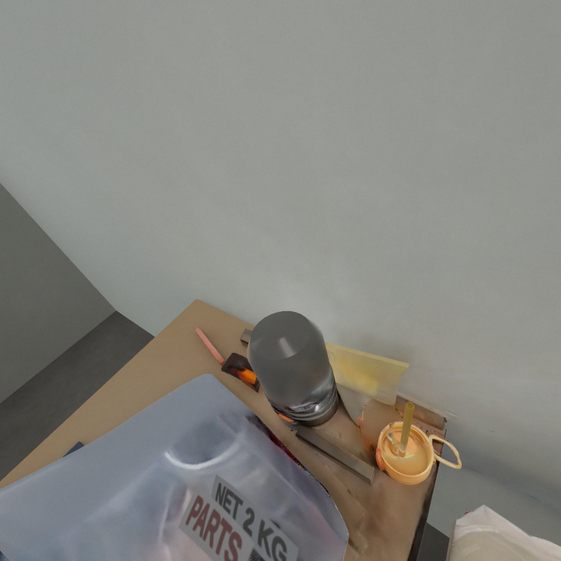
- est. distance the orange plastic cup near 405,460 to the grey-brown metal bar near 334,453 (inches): 3.7
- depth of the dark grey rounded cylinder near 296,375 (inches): 14.1
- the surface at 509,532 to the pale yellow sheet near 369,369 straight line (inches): 9.4
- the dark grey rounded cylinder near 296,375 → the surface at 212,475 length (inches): 7.3
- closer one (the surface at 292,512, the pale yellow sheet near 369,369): surface at 292,512
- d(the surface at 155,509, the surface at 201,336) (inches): 12.3
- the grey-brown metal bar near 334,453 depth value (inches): 16.2
